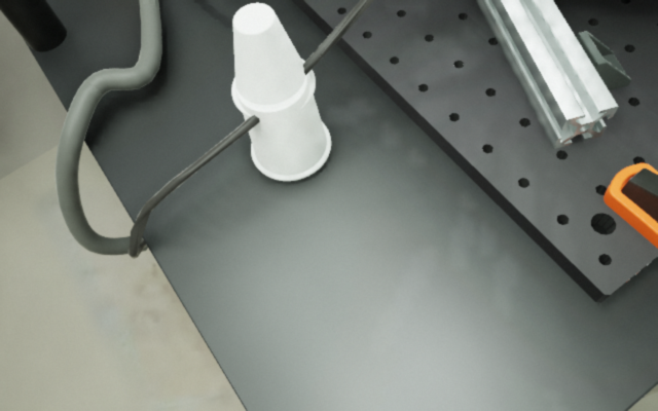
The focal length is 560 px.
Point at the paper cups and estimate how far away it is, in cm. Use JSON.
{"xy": [281, 124], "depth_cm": 26.0}
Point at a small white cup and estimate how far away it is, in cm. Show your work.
Location: (265, 44)
Endpoints: (268, 104), (269, 6)
Size in pixels = √((269 − 268)² + (104 − 6)²) = 98 px
Physical size ≈ 4.3 cm
Distance = focal length × physical size ÷ size in pixels = 560 × 4.3 ÷ 98 = 24.6 cm
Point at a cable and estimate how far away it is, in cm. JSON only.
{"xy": [148, 52], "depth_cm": 32.8}
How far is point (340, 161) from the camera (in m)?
0.30
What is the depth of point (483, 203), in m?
0.28
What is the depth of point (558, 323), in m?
0.25
